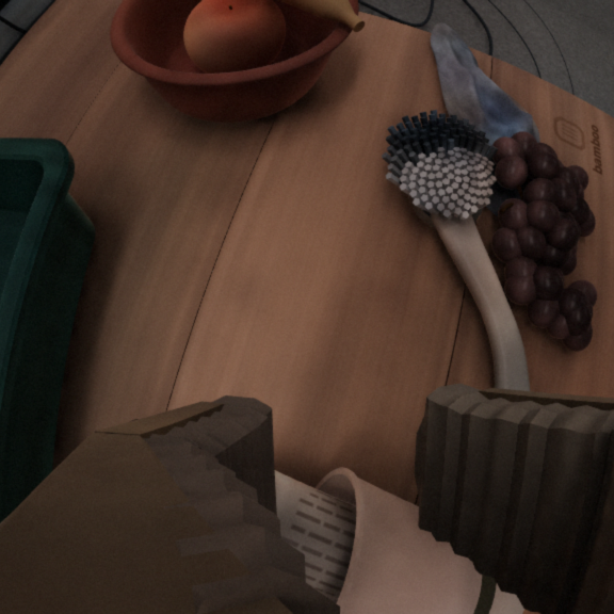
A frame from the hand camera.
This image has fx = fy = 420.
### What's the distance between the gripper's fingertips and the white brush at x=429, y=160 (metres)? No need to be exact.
0.18

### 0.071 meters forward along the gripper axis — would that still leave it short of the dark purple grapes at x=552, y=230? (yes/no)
Yes.

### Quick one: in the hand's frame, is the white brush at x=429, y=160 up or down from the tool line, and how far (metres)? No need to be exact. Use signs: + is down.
-0.11

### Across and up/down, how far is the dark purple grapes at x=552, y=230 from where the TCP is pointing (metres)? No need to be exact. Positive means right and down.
[0.13, -0.08]

